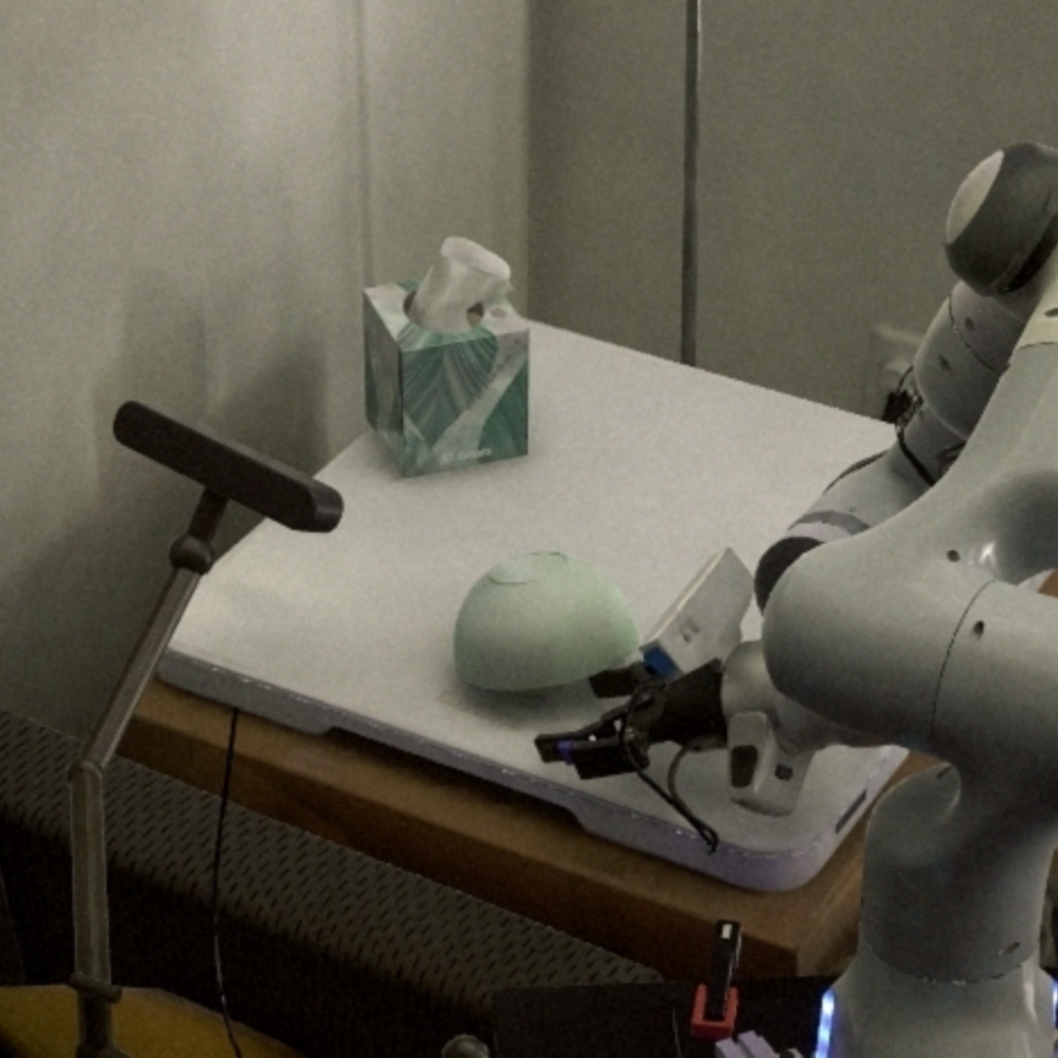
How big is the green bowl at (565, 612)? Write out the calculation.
Actual size: about 14.0 cm
Opposite edges: (453, 637), (627, 602)
Apparent size = sqrt((627 - 453)^2 + (637 - 602)^2) = 177 px
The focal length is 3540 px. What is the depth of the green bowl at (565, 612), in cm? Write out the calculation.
Depth = focal length * actual size / apparent size = 3540 * 14.0 / 177 = 280.0 cm
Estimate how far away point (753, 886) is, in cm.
266.6
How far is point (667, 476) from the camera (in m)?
3.08
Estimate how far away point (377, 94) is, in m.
3.41
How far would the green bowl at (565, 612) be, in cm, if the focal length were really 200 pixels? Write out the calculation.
Depth = focal length * actual size / apparent size = 200 * 14.0 / 177 = 15.8 cm
